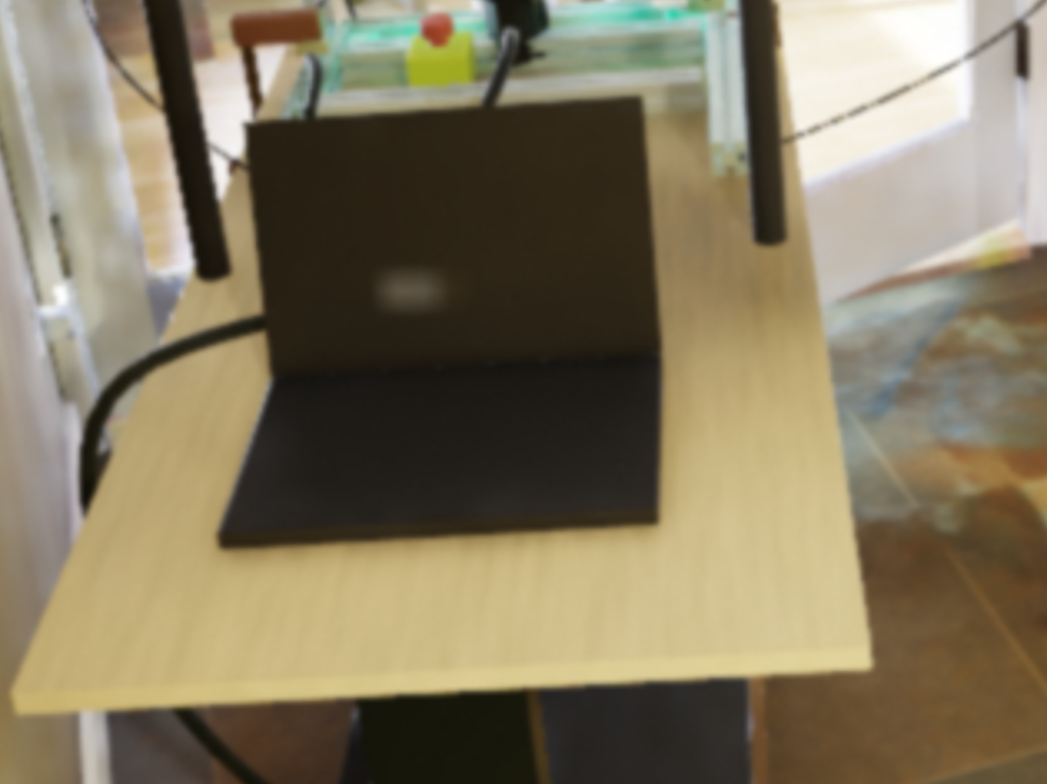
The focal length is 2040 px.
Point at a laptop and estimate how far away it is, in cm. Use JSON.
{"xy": [463, 230], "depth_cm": 173.5}
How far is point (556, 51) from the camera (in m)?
2.38
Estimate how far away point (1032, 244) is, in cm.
342.0
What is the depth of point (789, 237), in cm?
195.4
